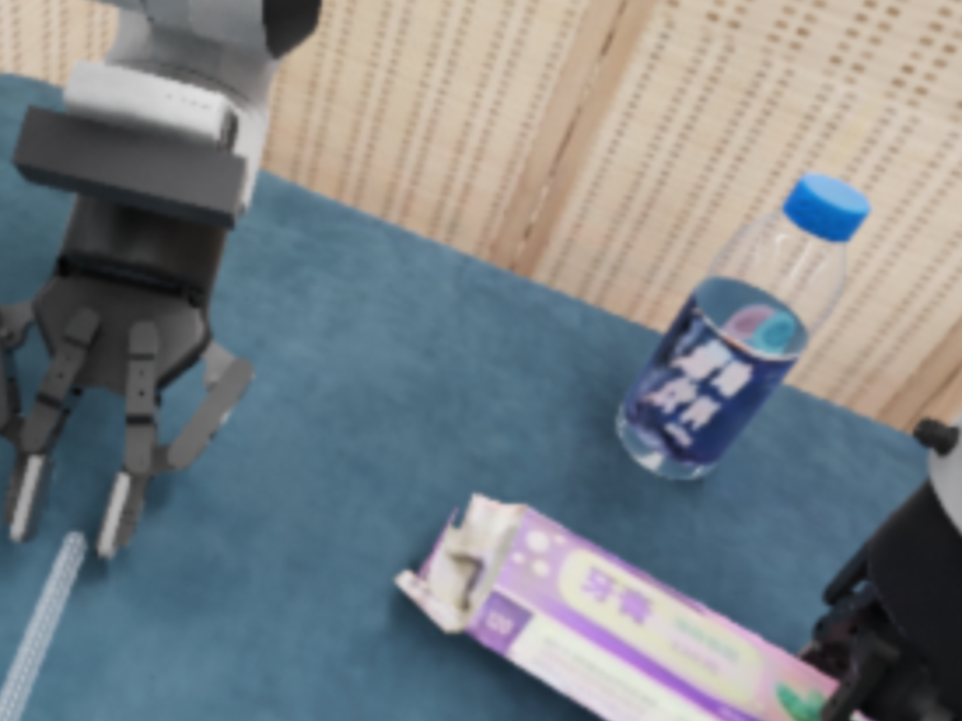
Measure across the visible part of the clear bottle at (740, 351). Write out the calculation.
Real size ≈ 7.0 cm
Opposite edges: (678, 308), (783, 381)
Apparent size = √((783 - 678)² + (381 - 308)²) = 128 px
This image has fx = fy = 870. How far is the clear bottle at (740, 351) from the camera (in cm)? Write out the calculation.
Depth = focal length × real size / apparent size = 870 × 7.0 / 128 = 47.6 cm
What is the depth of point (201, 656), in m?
0.39
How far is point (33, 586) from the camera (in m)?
0.40
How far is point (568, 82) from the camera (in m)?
0.95
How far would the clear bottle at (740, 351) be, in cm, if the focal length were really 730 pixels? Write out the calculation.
Depth = focal length × real size / apparent size = 730 × 7.0 / 128 = 39.9 cm
